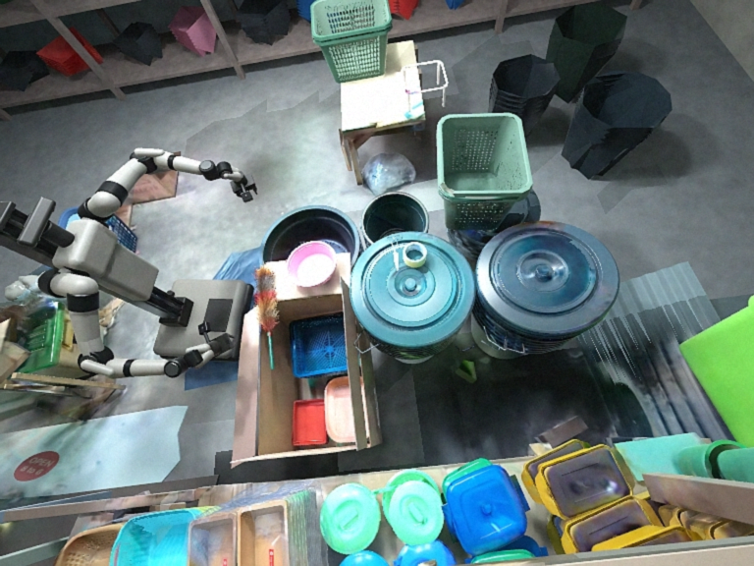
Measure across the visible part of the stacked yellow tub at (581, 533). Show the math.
Physical size ≈ 25.2 cm
Opposite edges: (561, 539), (651, 508)
Size in pixels = √((651 - 561)² + (539 - 508)²) = 95 px
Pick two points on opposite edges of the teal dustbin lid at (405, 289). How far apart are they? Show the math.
Physical size ≈ 50.4 cm
Opposite edges: (349, 289), (476, 289)
Size in pixels = 476 - 349 = 127 px
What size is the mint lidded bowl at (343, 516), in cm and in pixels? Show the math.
Physical size ≈ 19.4 cm
Opposite edges: (320, 518), (379, 518)
Size in pixels = 379 - 320 = 59 px
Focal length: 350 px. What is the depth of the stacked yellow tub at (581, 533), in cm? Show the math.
Depth = focal length · physical size / size in pixels = 350 · 25.2 / 95 = 92.8 cm
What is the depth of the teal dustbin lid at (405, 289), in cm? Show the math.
Depth = focal length · physical size / size in pixels = 350 · 50.4 / 127 = 138.9 cm
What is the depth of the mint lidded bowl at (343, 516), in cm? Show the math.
Depth = focal length · physical size / size in pixels = 350 · 19.4 / 59 = 115.1 cm
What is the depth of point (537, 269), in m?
1.347
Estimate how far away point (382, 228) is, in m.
2.025
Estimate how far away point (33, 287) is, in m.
1.933
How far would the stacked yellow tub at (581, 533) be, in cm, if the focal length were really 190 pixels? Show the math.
Depth = focal length · physical size / size in pixels = 190 · 25.2 / 95 = 50.4 cm
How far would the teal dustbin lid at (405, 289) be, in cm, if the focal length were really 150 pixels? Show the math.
Depth = focal length · physical size / size in pixels = 150 · 50.4 / 127 = 59.5 cm
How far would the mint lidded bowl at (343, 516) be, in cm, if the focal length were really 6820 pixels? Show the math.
Depth = focal length · physical size / size in pixels = 6820 · 19.4 / 59 = 2242.5 cm
